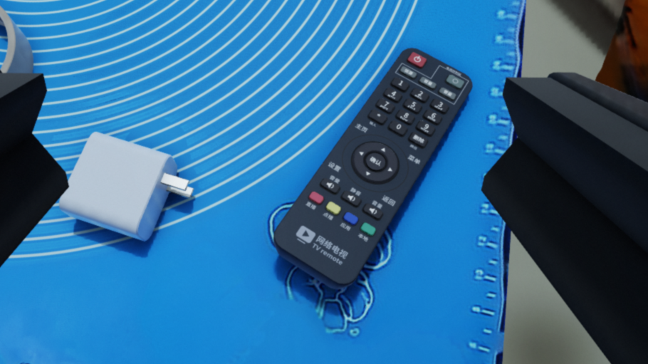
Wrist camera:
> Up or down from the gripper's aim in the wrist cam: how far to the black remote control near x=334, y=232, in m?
A correction of 0.101 m down.
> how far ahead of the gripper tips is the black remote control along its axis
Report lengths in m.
The black remote control is 0.117 m ahead.
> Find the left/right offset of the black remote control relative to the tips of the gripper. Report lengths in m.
0.026 m right, roughly.
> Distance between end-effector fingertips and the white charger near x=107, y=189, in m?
Roughly 0.186 m.
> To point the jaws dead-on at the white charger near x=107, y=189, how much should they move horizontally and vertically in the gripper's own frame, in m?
Move 0.093 m left and 0.086 m down.
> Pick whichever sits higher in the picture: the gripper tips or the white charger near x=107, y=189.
In the picture, the gripper tips appear higher than the white charger near x=107, y=189.
